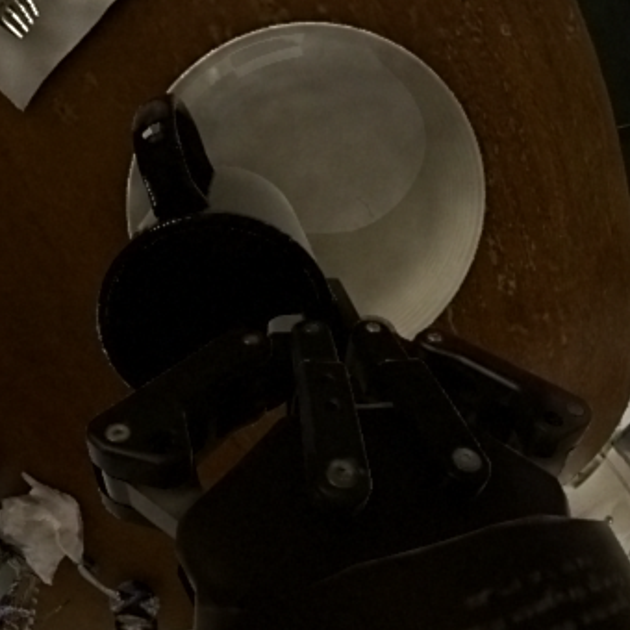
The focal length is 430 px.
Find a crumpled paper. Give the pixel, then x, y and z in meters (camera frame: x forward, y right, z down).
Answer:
(34, 519), at (0.344, -0.275, 0.223)

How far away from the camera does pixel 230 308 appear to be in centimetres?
23.1

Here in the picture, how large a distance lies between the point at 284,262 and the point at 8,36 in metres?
0.22

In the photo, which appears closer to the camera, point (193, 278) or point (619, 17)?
point (193, 278)

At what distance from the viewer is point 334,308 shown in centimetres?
14.5

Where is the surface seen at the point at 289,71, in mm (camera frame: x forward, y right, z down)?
(213, -9, -134)

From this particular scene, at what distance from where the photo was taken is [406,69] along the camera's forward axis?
8.41 inches

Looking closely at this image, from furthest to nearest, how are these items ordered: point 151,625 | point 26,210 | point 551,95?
point 151,625
point 551,95
point 26,210

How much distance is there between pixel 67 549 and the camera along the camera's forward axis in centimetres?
36.6

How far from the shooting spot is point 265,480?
0.08m

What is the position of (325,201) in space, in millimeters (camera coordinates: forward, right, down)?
(259, 7, -69)

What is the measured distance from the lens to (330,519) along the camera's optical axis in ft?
0.23

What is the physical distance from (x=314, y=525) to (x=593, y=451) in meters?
0.59

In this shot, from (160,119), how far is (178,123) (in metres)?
0.05

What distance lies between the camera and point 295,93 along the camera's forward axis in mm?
224

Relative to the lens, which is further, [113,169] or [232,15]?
[113,169]

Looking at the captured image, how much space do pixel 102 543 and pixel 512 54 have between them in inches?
23.91

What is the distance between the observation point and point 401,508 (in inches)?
2.98
